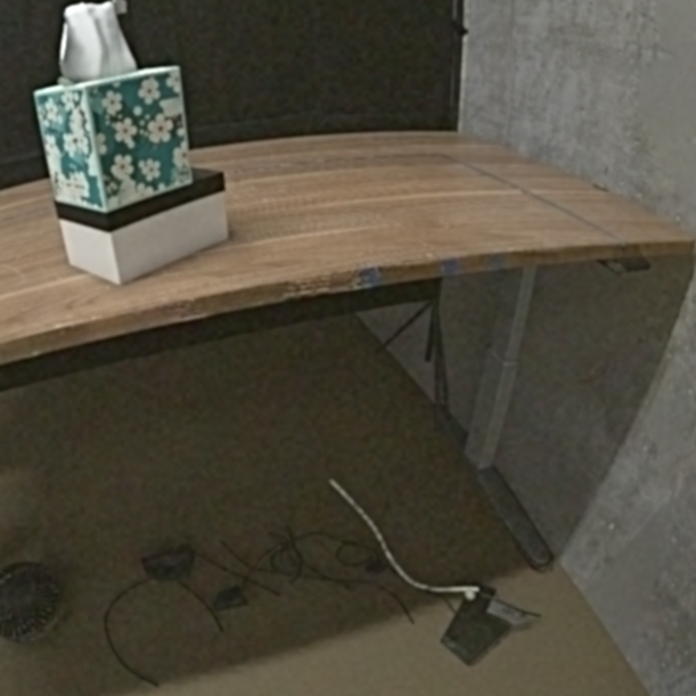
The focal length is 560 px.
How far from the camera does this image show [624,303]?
102.2 cm

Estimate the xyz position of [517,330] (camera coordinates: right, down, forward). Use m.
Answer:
(0.406, -0.049, 1.300)

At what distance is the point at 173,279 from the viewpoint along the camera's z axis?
557mm

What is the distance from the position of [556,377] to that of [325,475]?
2.239ft

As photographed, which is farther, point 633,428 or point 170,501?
point 170,501

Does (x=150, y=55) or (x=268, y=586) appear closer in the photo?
(x=150, y=55)

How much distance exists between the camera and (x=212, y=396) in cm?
180.5

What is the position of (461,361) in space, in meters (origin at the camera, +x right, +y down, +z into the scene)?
(0.337, 0.034, 1.632)

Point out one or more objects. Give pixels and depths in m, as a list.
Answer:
- white box (197, 222): 0.608 m
- black box lid (105, 220): 0.507 m
- teal floral tissue box (97, 139): 0.461 m

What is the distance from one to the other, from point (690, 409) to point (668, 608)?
420 millimetres

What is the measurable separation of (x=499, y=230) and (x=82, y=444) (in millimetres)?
1411

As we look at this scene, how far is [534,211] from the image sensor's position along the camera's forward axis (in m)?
0.811

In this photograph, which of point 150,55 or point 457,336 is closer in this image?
point 150,55

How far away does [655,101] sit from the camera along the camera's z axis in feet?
2.757

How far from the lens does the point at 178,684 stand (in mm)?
960

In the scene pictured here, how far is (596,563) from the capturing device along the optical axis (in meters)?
1.161

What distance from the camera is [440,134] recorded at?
4.322 ft

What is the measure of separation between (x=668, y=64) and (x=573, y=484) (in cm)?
92.3
